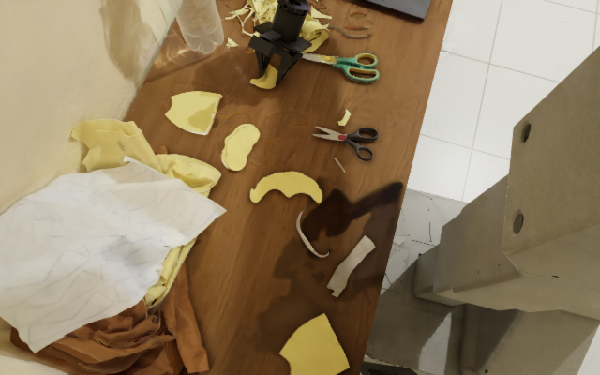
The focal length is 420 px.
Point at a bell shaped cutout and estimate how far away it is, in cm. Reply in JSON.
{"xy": [183, 108], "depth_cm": 87.7}
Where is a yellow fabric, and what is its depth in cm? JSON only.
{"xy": [113, 132], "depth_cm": 76.8}
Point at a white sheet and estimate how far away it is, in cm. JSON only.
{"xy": [107, 222], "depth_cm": 67.5}
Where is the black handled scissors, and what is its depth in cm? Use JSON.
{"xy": [334, 134], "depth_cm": 85.7}
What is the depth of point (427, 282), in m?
1.072
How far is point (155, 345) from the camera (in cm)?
64.1
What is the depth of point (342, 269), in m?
0.766
